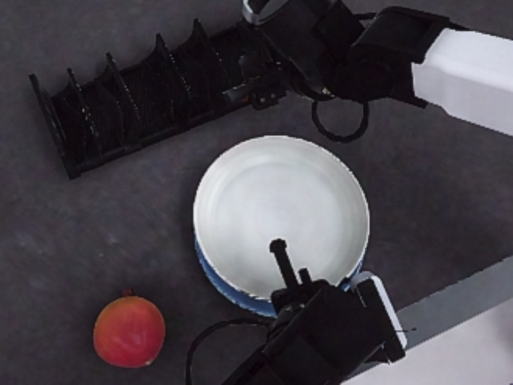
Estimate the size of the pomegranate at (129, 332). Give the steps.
Physical size ≈ 7.9 cm
Edge pixels: (103, 359), (155, 307)
Size in pixels = √((155 - 103)² + (359 - 307)²) = 74 px
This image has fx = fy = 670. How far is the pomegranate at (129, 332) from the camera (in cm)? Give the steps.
Depth = focal length · physical size / size in pixels = 670 · 7.9 / 74 = 71.5 cm
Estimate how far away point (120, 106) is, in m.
0.895
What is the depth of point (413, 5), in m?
0.955
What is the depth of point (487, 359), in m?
0.755
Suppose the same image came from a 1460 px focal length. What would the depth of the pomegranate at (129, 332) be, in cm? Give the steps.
Depth = focal length · physical size / size in pixels = 1460 · 7.9 / 74 = 155.9 cm
